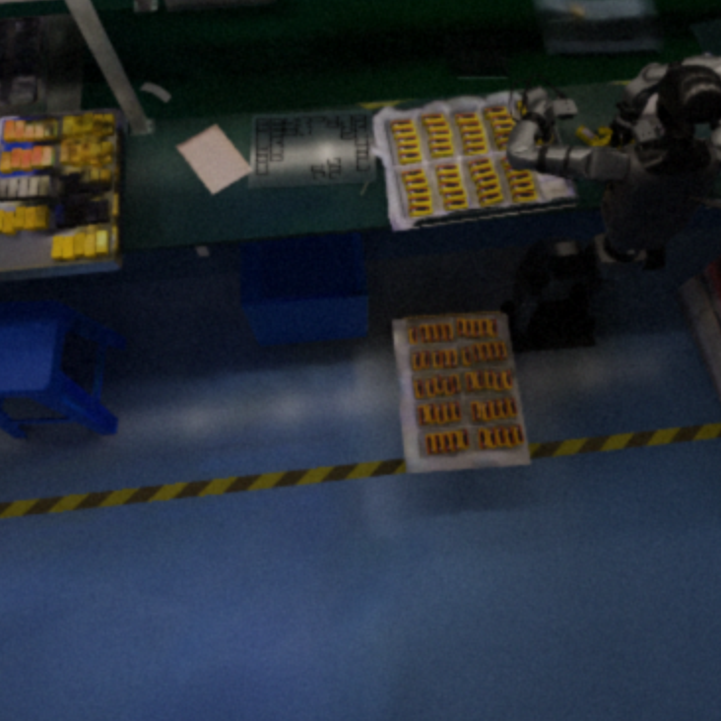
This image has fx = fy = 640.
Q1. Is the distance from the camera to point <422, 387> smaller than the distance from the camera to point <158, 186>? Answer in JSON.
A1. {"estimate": false}

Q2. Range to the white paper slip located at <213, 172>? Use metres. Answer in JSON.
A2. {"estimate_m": 1.71}

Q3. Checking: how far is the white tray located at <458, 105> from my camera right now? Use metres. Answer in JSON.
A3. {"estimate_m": 1.75}

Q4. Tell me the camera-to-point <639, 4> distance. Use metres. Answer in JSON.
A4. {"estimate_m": 1.87}

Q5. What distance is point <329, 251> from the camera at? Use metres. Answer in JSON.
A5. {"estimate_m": 2.47}

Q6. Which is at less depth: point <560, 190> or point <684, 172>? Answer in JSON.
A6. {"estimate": "point <684, 172>"}

